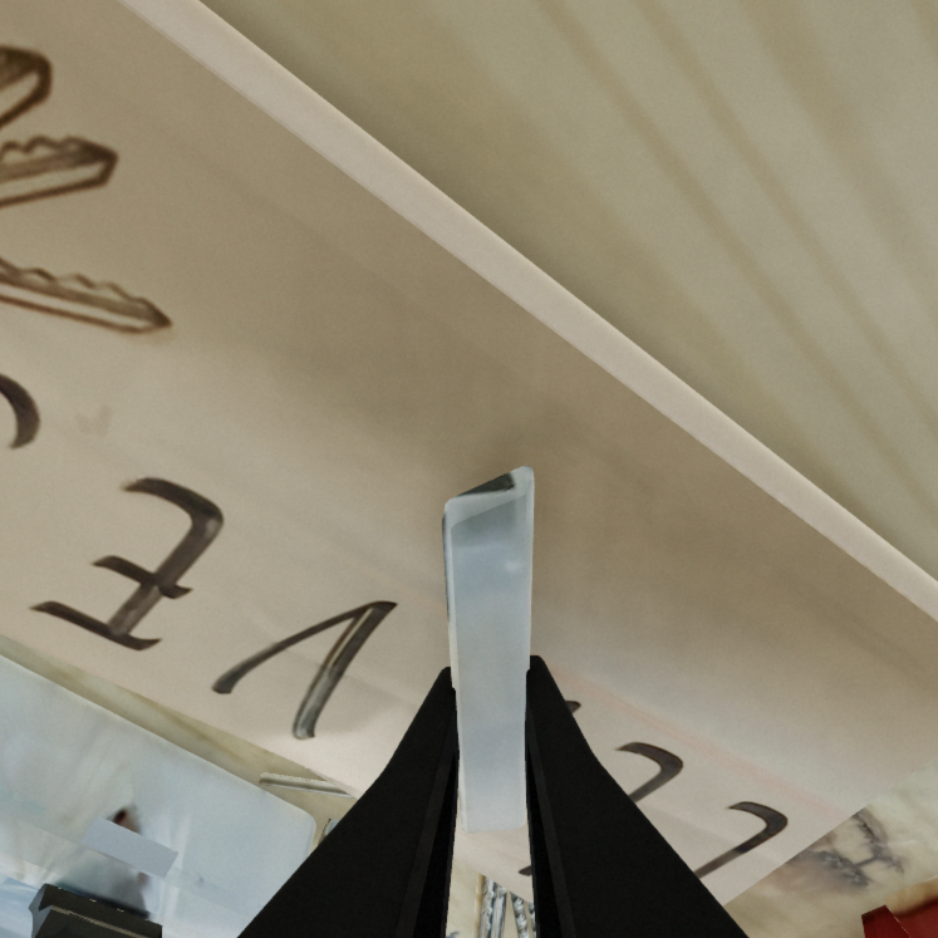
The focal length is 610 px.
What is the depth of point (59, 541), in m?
0.119
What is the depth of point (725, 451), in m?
0.119
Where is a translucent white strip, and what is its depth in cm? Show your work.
Position in the image: (492, 735)
Opposite edges: (449, 649), (529, 651)
Span in the image = √((529 − 449)² + (651 − 649)²) = 80 px
Physical span ≈ 1.4 cm
Depth = focal length × physical span / span in the image = 610 × 1.4 / 80 = 10.7 cm
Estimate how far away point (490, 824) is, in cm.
13.5
